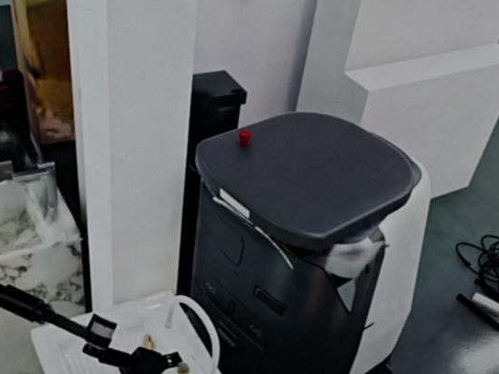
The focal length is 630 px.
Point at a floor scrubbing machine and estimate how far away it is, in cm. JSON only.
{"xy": [321, 260], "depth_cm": 169.6}
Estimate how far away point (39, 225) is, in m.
2.410
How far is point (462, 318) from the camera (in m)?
2.912
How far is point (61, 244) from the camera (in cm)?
222.9
